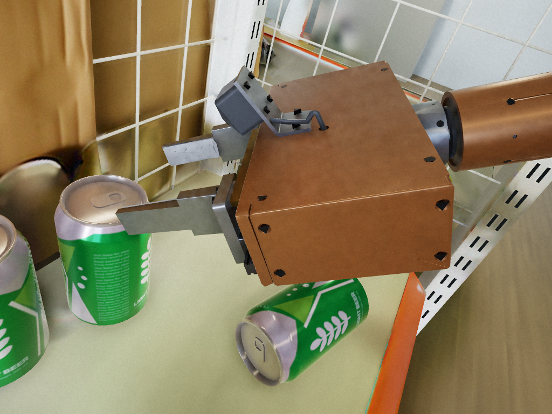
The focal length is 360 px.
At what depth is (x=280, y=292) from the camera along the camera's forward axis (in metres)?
0.299

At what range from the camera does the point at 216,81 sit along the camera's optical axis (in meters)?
0.426

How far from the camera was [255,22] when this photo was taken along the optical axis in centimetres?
38.7

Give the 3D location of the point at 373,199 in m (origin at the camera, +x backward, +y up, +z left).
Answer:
(-0.135, 0.003, -0.036)

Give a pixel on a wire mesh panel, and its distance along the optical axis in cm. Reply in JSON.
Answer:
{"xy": [138, 54], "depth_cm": 30.5}

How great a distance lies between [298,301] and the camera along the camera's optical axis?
0.285m

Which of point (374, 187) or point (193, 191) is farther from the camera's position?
point (193, 191)

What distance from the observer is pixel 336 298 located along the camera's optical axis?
29.8 centimetres

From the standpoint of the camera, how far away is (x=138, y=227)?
20.4 centimetres

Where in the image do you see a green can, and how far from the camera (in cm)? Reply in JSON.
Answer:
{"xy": [105, 297], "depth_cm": 26.6}

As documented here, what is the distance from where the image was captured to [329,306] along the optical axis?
0.291 metres

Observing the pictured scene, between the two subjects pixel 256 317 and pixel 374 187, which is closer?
pixel 374 187

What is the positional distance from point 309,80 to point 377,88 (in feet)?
0.189

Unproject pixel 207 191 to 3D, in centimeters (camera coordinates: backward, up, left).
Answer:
(-18.5, 0.8, 3.5)

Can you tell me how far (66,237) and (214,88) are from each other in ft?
0.863

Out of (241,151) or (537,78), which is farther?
(241,151)

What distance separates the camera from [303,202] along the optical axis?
14.1 centimetres

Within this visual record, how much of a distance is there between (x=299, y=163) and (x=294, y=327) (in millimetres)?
148
